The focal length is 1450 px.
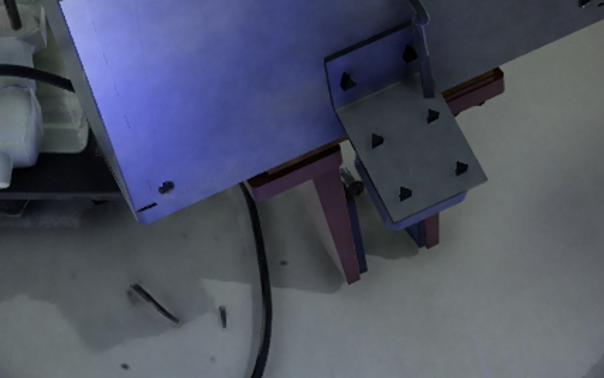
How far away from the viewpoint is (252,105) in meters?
0.37

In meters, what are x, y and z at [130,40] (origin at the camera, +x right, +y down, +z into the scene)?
(-0.040, -0.035, 0.341)

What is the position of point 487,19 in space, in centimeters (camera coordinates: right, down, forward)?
(4.8, -4.4, 38.9)

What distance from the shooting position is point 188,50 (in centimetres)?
35.1

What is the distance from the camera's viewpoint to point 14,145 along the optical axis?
1.490 feet

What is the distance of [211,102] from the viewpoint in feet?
1.20

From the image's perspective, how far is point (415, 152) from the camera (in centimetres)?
38.0

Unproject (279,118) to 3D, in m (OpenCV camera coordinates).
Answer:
(-0.006, -0.018, 0.380)

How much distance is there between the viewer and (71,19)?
0.33 m

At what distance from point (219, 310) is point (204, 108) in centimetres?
11.1

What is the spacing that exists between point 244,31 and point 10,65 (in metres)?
0.12

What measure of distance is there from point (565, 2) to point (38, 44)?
17.4cm

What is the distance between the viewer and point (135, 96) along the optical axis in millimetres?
353

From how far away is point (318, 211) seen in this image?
43.7 centimetres

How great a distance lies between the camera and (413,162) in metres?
0.38

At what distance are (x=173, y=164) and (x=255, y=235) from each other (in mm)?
99

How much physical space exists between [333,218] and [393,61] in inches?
2.61
